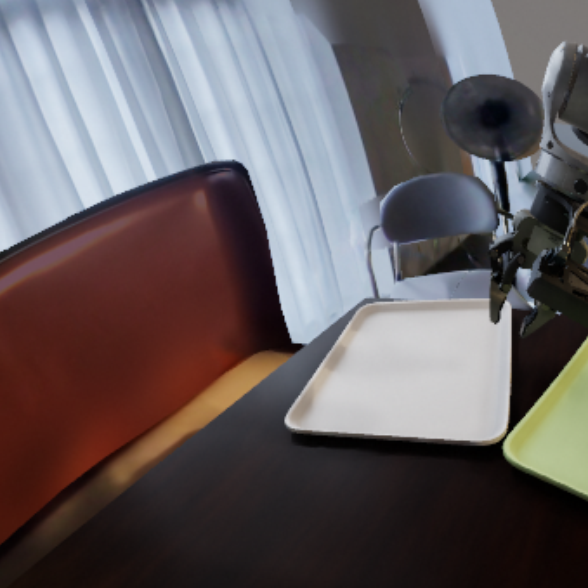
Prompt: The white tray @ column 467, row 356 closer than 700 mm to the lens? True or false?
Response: true

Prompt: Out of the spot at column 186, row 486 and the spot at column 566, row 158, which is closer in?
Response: spot at column 566, row 158

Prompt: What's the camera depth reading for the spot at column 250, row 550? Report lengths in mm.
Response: 312

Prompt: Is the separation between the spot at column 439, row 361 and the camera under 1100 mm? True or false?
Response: true

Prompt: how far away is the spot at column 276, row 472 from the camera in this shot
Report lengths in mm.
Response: 396

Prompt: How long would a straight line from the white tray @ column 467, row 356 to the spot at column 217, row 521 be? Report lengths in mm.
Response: 327

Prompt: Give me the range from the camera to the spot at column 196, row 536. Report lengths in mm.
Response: 338

